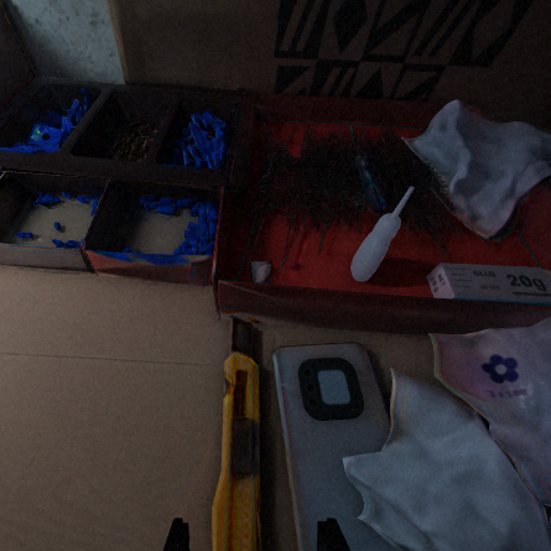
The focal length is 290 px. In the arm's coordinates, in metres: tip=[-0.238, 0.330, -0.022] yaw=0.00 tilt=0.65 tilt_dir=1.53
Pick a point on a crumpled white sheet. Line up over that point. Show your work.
Crumpled white sheet: at (426, 462)
Where the gripper would land: (244, 513)
Gap right in the image ~ 0.113 m
Gap up in the image ~ 0.027 m
Image right, in the arm's axes = (cos(yaw), sin(yaw)) = (cos(0.00), sin(0.00)) = (1.000, 0.000)
Image up, in the arm's axes = (-sin(yaw), cos(yaw)) = (0.000, 1.000)
Move = gap right * image right + gap up * image up = 0.113 * (1.000, 0.000) + 0.027 * (0.000, 1.000) = (0.113, 0.027) m
Goal = tip + move = (-0.238, 0.330) + (0.113, 0.027) = (-0.125, 0.357) m
Length of the move = sqrt(0.113**2 + 0.027**2) = 0.116 m
Lined up to begin with (within 0.02 m)? 0.116 >= 0.02, so no
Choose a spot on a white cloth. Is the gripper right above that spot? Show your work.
White cloth: at (499, 169)
Where the gripper would land: (244, 513)
Gap right in the image ~ 0.303 m
Gap up in the image ~ 0.327 m
Image right, in the arm's axes = (cos(yaw), sin(yaw)) = (cos(0.00), sin(0.00)) = (1.000, 0.000)
Image up, in the arm's axes = (-sin(yaw), cos(yaw)) = (0.000, 1.000)
Move = gap right * image right + gap up * image up = 0.303 * (1.000, 0.000) + 0.327 * (0.000, 1.000) = (0.303, 0.327) m
Goal = tip + move = (-0.238, 0.330) + (0.303, 0.327) = (0.065, 0.657) m
Length of the move = sqrt(0.303**2 + 0.327**2) = 0.446 m
Lined up (within 0.02 m)? 0.446 >= 0.02, so no
